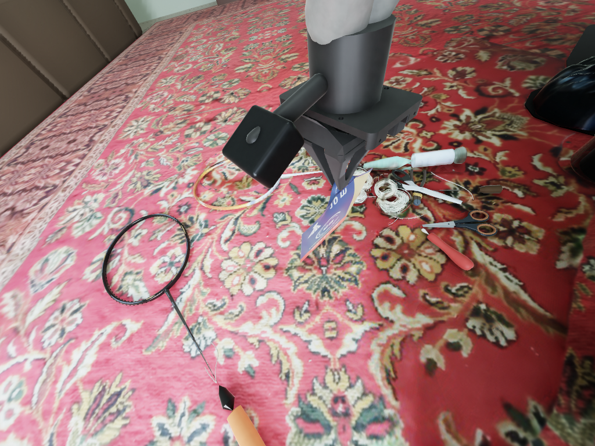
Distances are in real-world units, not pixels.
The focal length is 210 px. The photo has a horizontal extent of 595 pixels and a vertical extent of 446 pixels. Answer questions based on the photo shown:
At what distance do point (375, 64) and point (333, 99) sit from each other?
0.032 meters

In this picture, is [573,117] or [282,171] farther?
[573,117]

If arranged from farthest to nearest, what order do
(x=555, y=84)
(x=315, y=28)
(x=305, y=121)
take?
(x=555, y=84) > (x=305, y=121) > (x=315, y=28)

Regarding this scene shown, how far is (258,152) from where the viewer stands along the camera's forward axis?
0.128 m

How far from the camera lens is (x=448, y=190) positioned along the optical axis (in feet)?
1.394

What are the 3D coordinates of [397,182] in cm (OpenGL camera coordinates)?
(22.0, 9.0, -45.7)

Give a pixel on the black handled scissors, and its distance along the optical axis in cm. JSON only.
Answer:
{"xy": [432, 193], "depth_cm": 41.9}

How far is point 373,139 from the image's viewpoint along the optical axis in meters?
0.142

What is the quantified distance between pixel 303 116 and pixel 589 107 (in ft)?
2.187

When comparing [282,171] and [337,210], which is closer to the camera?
[282,171]

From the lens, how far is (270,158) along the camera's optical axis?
0.127 meters

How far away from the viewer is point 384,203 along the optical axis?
435 millimetres

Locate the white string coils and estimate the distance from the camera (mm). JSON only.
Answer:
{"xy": [381, 199], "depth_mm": 440}

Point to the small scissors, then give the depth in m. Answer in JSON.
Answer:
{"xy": [447, 225], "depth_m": 0.387}

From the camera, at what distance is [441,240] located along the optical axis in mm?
362

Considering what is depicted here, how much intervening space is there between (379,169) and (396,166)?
36mm

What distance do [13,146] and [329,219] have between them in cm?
160.3

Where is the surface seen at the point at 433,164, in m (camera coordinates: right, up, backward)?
(0.299, 0.129, -0.457)

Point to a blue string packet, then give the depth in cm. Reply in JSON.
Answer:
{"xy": [325, 228], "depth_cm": 32.3}

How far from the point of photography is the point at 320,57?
0.136 m

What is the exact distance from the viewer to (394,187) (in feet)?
1.429

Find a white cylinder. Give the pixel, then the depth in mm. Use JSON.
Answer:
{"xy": [447, 154], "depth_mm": 443}
